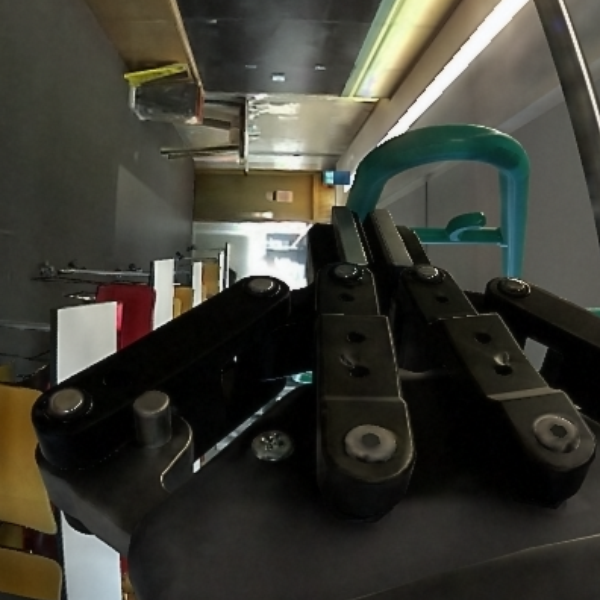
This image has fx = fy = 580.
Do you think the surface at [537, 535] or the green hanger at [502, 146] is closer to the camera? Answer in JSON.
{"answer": "surface at [537, 535]"}
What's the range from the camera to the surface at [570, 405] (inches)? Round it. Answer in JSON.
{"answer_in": 3}
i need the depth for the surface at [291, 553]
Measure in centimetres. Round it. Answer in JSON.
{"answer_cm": 7}
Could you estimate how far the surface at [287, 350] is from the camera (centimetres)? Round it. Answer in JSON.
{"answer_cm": 12}
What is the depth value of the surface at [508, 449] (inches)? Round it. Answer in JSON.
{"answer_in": 3}
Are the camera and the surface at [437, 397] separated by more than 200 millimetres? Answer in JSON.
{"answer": false}
